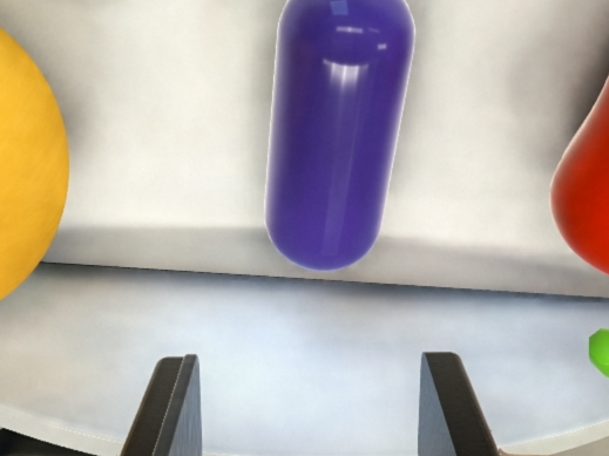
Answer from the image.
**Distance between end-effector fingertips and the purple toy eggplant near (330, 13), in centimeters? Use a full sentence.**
The purple toy eggplant near (330, 13) lies roughly 7 centimeters from the fingertips.

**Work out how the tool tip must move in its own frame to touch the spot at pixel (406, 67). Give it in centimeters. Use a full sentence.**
My fingers reach the spot at pixel (406, 67) once I move 2 centimeters to the right, 6 centimeters up and 3 centimeters forward.

